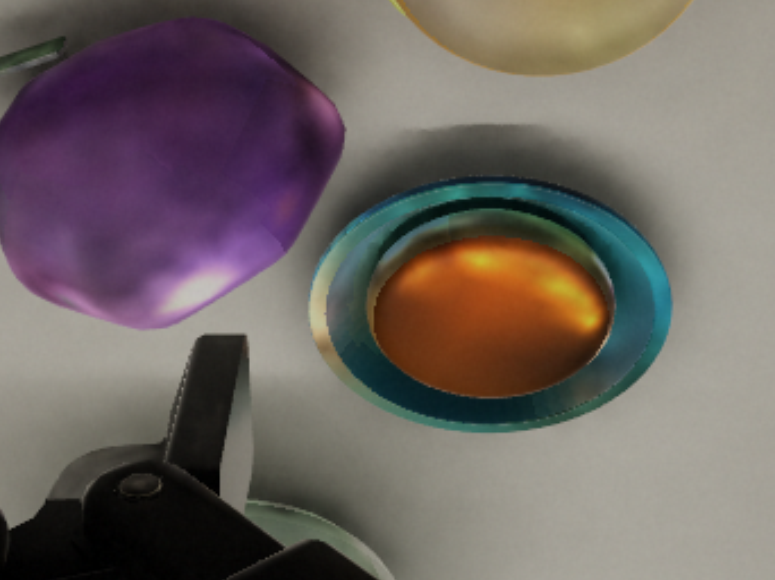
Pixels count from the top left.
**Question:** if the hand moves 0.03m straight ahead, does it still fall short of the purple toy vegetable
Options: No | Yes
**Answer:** Yes

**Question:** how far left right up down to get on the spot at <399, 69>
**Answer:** Left 0.017m / up 0.017m

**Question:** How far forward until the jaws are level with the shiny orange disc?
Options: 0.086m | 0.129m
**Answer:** 0.129m

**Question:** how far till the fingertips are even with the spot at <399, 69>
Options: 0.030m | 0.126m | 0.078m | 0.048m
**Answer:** 0.126m

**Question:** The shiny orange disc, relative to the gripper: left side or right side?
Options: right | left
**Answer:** right

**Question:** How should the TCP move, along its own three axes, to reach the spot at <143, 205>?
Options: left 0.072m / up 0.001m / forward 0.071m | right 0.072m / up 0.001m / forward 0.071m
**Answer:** left 0.072m / up 0.001m / forward 0.071m

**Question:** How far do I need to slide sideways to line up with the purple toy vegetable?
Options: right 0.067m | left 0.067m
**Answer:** left 0.067m

